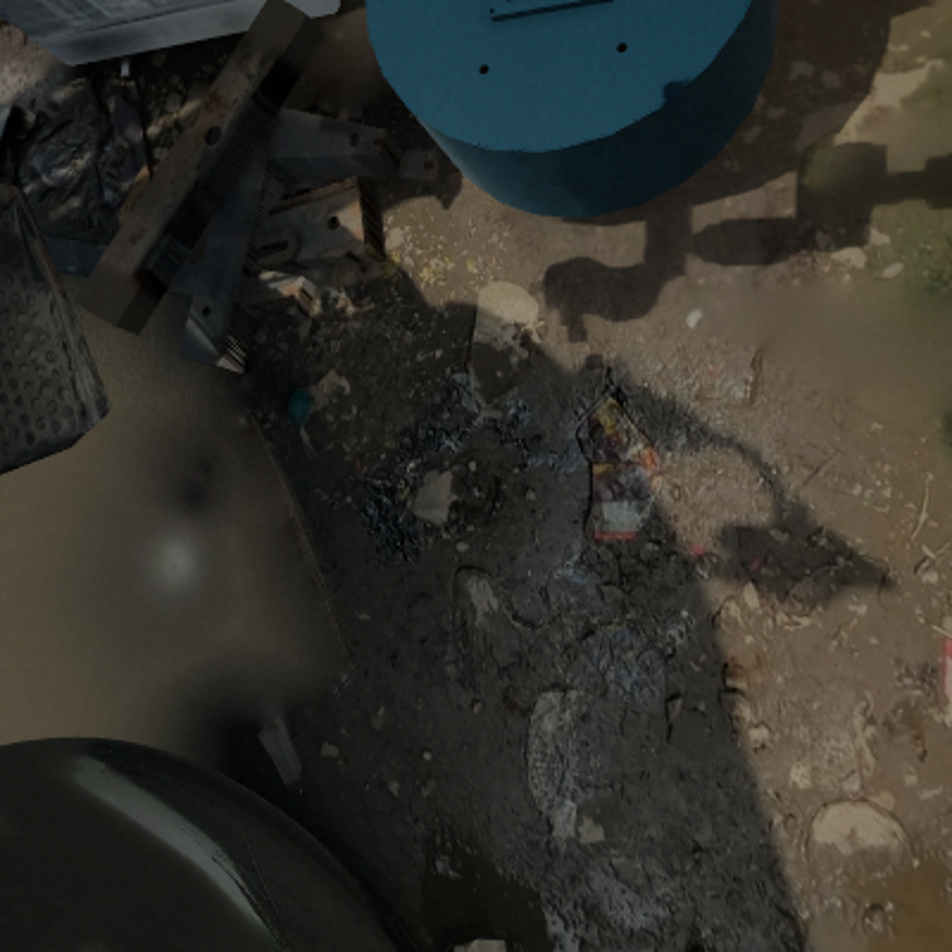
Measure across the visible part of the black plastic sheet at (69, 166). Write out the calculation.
Actual size ≈ 33.3 cm
Endpoints: (50, 232), (98, 71)
Apparent size = sqrt((98 - 50)^2 + (232 - 71)^2) = 168 px
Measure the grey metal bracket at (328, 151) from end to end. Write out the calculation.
Actual size ≈ 22.7 cm
Endpoints: (271, 140), (399, 166)
Apparent size = sqrt((399 - 271)^2 + (166 - 140)^2) = 131 px
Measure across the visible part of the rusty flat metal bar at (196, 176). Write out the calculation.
Actual size ≈ 63.2 cm
Endpoints: (104, 321), (302, 10)
Apparent size = sqrt((302 - 104)^2 + (321 - 10)^2) = 369 px
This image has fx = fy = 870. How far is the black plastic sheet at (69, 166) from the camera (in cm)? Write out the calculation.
Distance from the camera = focal length * actual size / apparent size = 870 * 33.3 / 168 = 172.4 cm
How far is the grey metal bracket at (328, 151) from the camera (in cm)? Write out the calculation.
Distance from the camera = focal length * actual size / apparent size = 870 * 22.7 / 131 = 150.8 cm
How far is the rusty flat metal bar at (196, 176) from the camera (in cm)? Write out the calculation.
Distance from the camera = focal length * actual size / apparent size = 870 * 63.2 / 369 = 149.0 cm
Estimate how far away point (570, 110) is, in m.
1.121
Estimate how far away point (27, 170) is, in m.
1.745
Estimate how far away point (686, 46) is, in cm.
108.1
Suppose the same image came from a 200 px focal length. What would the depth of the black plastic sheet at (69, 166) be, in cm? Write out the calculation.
Distance from the camera = focal length * actual size / apparent size = 200 * 33.3 / 168 = 39.6 cm
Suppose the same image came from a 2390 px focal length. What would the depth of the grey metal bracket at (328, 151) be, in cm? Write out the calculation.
Distance from the camera = focal length * actual size / apparent size = 2390 * 22.7 / 131 = 414.1 cm
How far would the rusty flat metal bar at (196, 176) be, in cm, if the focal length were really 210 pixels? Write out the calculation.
Distance from the camera = focal length * actual size / apparent size = 210 * 63.2 / 369 = 36.0 cm
